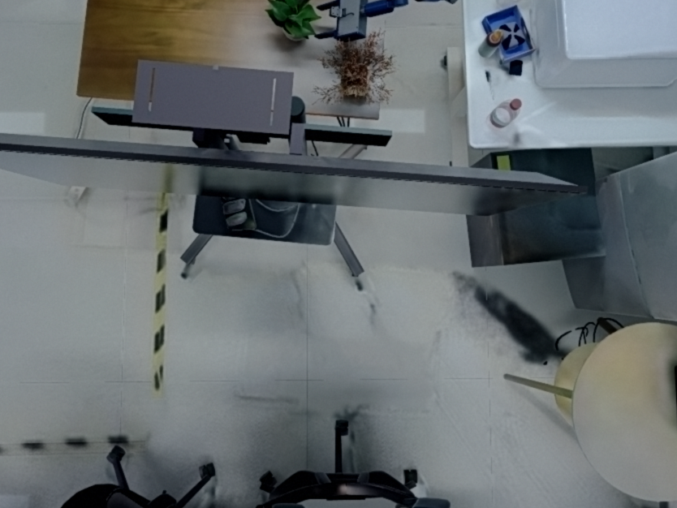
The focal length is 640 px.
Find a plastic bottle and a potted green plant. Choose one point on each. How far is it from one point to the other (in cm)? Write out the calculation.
Plastic bottle: pixel (493, 120), depth: about 206.6 cm
Potted green plant: pixel (289, 13), depth: about 201.8 cm
Gap in the image plane: about 73.5 cm
Depth gap = 206.6 - 201.8 = 4.8 cm
Total distance = sqrt(gap in the image plane^2 + depth gap^2) = sqrt(73.5^2 + 4.8^2) = 73.7 cm
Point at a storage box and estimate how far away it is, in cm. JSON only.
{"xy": [601, 44], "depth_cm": 192.5}
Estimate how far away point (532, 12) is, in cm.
218.3
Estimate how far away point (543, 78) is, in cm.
211.1
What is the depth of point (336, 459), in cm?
264.0
